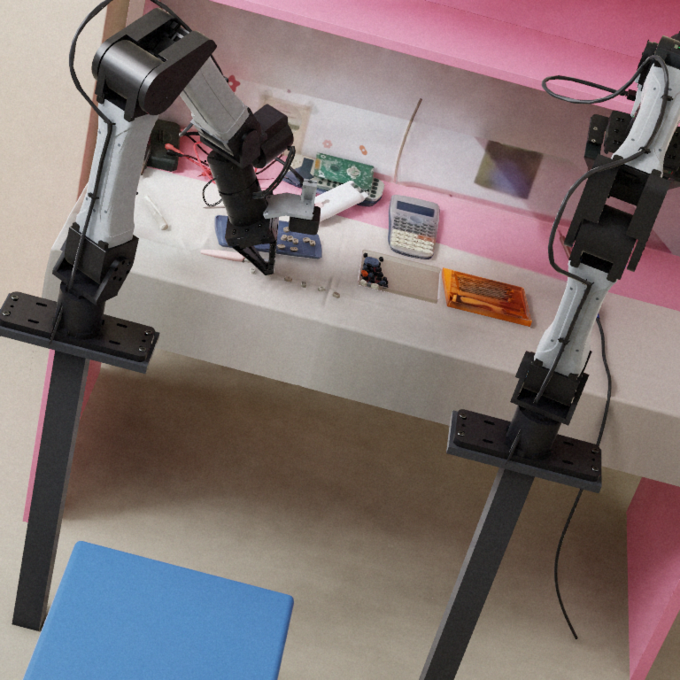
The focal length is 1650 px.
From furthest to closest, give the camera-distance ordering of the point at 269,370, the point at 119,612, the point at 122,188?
the point at 269,370
the point at 119,612
the point at 122,188

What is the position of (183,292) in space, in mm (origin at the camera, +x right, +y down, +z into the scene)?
(-221, -67, 2339)

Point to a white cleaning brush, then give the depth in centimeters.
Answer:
(356, 194), 257.5 centimeters

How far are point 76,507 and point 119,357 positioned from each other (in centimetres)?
63.6

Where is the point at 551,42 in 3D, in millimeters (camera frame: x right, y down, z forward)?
(319, -449, 2495)

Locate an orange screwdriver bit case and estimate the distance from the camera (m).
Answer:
(475, 289), 2.477 m

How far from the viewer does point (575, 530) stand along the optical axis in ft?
9.766

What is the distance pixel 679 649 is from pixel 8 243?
136.3 centimetres

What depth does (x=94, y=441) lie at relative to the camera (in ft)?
9.424

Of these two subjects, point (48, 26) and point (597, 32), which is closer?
point (597, 32)

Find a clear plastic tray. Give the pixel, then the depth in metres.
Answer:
(413, 286), 2.457 metres

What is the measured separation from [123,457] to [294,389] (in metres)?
0.403

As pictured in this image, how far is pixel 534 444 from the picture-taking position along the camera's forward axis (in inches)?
85.43

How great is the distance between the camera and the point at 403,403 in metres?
2.399

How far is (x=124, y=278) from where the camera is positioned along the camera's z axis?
2.142 metres

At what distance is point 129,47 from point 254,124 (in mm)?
271

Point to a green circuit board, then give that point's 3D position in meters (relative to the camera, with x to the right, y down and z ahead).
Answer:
(336, 169), at (-0.006, -0.272, 2.633)

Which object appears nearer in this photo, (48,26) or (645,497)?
(48,26)

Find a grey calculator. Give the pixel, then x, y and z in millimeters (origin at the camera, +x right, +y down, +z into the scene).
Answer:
[413, 227], at (114, -174, 2573)

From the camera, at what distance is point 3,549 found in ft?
8.602

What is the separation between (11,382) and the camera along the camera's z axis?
9.669ft

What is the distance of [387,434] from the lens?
10.082 ft
